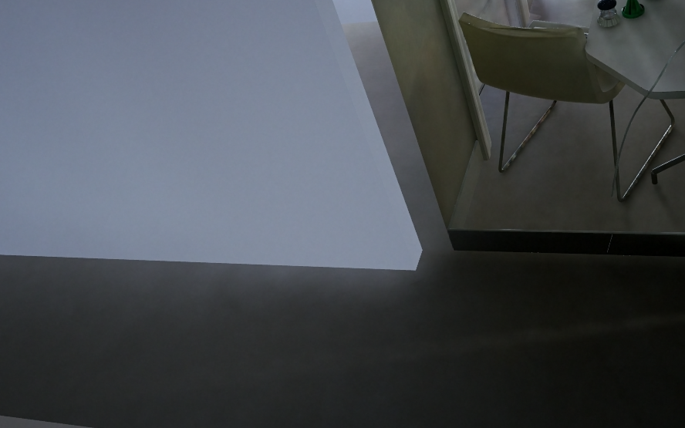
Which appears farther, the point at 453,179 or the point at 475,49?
the point at 453,179

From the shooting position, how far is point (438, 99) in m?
3.42

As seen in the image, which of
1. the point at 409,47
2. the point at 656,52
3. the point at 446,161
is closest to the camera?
the point at 656,52

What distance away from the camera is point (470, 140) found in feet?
12.34

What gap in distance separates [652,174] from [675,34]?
664 millimetres

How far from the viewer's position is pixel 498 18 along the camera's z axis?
4302 mm

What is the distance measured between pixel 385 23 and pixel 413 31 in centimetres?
24.4

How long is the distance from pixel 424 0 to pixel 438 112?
38.9 cm

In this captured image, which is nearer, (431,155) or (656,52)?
(656,52)

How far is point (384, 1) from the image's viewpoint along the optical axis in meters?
2.96

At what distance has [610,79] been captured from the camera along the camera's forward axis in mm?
3319

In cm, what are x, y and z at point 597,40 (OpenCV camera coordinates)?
(79.1, -53.9, 306.3)

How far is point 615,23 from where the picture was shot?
3.08 meters

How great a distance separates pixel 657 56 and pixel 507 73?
53.6cm

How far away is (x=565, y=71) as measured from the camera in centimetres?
315.2

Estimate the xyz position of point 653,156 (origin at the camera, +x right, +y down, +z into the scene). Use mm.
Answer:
(1139, -212, 3610)

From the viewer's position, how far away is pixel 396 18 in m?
3.05
